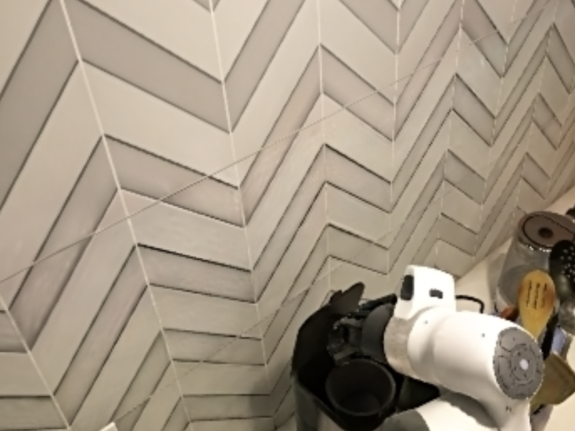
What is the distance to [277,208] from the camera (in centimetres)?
91.1

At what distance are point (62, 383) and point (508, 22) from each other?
889 mm

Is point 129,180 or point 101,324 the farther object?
point 101,324

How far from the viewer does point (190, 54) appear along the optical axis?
0.70 m

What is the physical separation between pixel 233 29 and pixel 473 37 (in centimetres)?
49.0

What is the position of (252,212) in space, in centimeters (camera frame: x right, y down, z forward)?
(-4.6, -0.4, 88.0)

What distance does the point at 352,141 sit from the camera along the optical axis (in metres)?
0.95

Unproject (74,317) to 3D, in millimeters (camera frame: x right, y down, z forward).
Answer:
(-240, 117, 763)

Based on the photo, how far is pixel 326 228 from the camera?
1011 millimetres

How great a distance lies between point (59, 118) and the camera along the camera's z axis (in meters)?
0.64

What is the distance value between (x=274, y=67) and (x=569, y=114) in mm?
938

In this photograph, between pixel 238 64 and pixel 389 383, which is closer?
pixel 238 64

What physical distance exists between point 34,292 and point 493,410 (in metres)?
0.50

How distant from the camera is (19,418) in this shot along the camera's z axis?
30.64 inches

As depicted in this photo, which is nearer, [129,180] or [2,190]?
[2,190]

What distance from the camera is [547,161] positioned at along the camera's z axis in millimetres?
1482

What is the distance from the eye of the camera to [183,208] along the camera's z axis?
796 millimetres
